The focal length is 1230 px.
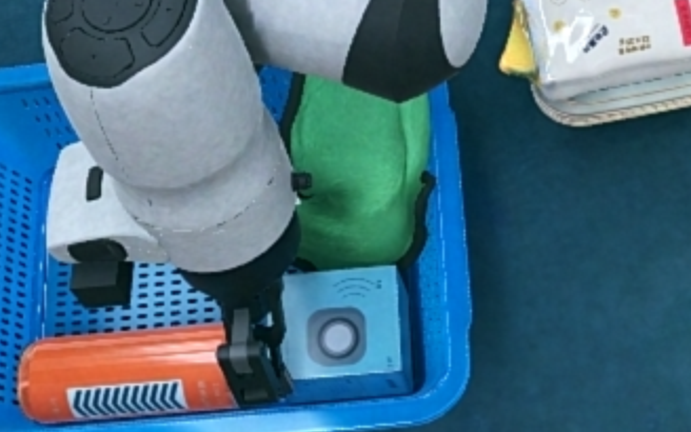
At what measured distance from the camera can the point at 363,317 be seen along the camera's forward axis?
0.81 metres

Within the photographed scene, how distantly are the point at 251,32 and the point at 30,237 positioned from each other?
0.39 metres

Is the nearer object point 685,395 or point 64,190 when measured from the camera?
point 64,190

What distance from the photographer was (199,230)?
2.053 ft

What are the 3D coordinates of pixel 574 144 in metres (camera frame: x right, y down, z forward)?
(0.171, -0.053, 0.910)

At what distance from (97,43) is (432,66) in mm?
156

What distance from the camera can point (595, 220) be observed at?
2.913ft

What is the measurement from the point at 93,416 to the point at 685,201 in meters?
0.44

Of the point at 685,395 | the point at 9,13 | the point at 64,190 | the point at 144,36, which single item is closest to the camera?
the point at 144,36

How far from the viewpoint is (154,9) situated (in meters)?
0.53

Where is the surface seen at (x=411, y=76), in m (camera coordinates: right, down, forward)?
(0.032, -0.066, 0.586)

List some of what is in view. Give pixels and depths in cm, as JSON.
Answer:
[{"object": "orange drink can", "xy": [108, 380], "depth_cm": 84.2}]

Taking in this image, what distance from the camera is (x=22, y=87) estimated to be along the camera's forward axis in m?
0.88

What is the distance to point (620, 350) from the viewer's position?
0.85 m

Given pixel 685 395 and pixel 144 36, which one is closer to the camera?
pixel 144 36

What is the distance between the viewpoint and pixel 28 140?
927 millimetres

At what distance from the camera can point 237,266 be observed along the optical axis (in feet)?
2.22

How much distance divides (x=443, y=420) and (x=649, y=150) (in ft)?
0.81
